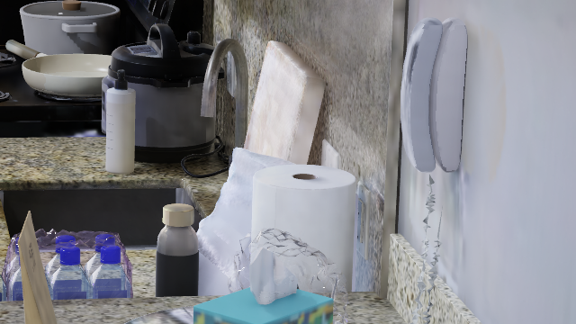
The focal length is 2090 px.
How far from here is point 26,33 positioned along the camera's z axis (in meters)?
5.274

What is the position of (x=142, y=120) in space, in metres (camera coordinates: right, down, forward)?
(-0.312, -0.090, 4.494)

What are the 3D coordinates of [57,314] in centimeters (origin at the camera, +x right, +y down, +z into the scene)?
(-34.4, 22.8, 312.5)

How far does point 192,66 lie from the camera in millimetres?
4490

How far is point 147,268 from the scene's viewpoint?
12.387 feet

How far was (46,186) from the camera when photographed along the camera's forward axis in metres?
4.371

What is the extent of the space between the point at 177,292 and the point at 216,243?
0.169m

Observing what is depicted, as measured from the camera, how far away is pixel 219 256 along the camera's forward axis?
11.223 feet

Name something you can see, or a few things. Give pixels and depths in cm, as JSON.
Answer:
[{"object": "pot lid", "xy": [74, 7], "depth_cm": 529.6}, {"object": "black bottle", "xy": [172, 281], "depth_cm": 329.6}, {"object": "black cooker lid", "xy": [137, 63], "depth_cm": 448.0}, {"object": "translucent white bottle", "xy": [121, 117], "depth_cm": 440.6}]

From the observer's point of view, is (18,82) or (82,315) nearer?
(82,315)

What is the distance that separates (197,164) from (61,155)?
0.992 feet

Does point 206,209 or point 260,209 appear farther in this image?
point 206,209

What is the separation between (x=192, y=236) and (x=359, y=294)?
0.279m

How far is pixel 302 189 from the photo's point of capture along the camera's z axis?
10.630ft

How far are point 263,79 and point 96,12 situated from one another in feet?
4.723

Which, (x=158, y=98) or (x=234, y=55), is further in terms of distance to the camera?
(x=158, y=98)

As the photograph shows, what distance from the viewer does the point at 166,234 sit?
329.0 cm

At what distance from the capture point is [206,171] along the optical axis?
14.735 ft
